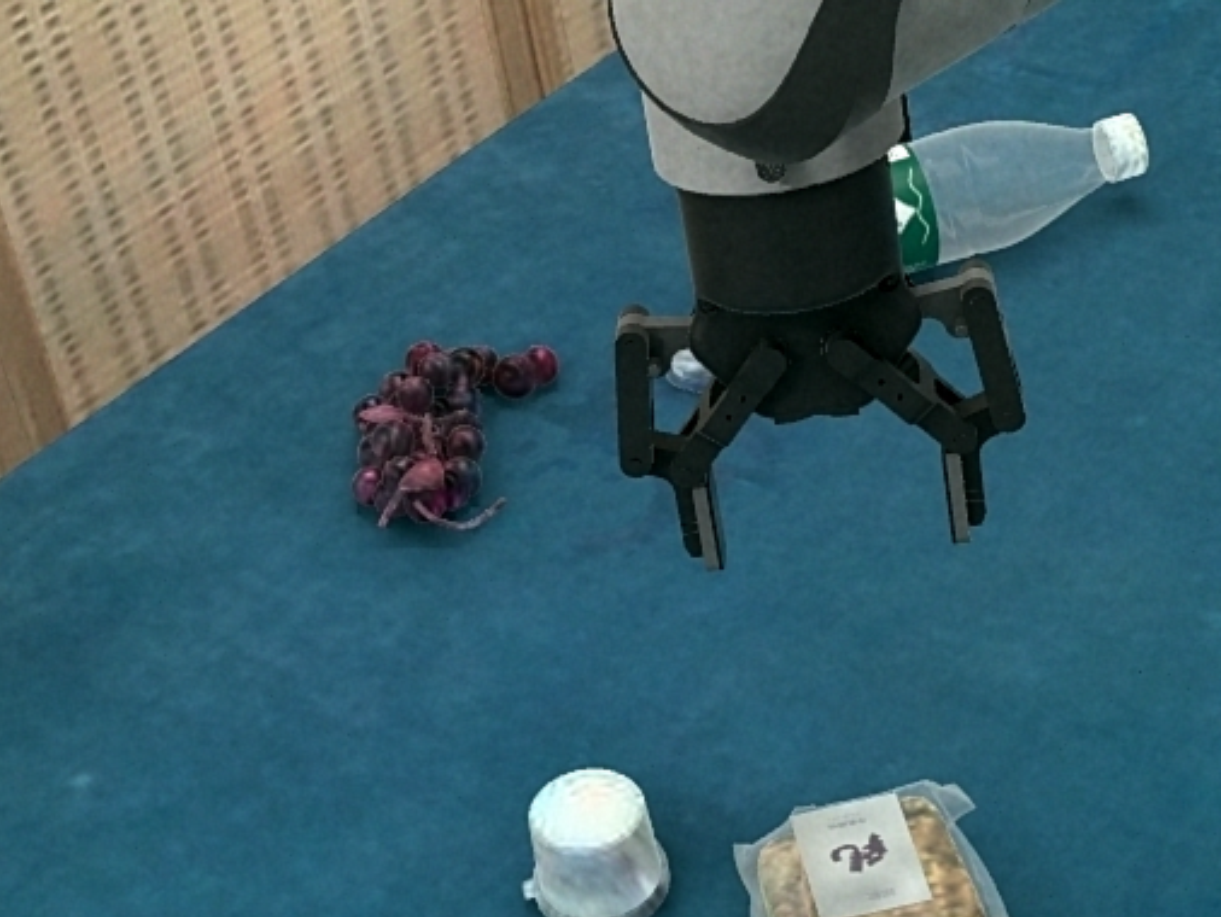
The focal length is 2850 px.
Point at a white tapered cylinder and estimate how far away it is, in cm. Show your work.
Location: (575, 860)
Opposite edges: (574, 772), (611, 916)
Span in pixels = sqrt((611 - 574)**2 + (916 - 772)**2) = 149 px
Real span ~ 6.1 cm
Distance from the camera = focal length * real span / span in pixels = 2850 * 6.1 / 149 = 116.7 cm
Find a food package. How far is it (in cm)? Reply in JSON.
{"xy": [843, 908], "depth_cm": 108.1}
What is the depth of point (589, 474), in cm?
138.6
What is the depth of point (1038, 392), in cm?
137.0
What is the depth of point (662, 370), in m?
1.043
